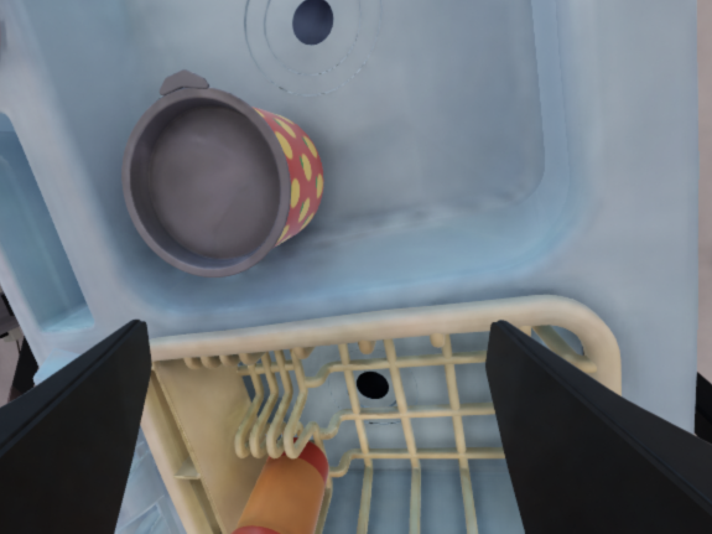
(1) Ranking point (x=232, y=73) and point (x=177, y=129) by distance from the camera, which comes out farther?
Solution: point (x=232, y=73)
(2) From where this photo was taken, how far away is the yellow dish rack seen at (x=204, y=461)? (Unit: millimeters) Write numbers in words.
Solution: one hundred seventy-nine millimetres
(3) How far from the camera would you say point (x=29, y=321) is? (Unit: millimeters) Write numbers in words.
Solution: one hundred seventy-three millimetres
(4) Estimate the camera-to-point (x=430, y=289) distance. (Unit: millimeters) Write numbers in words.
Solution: one hundred forty millimetres
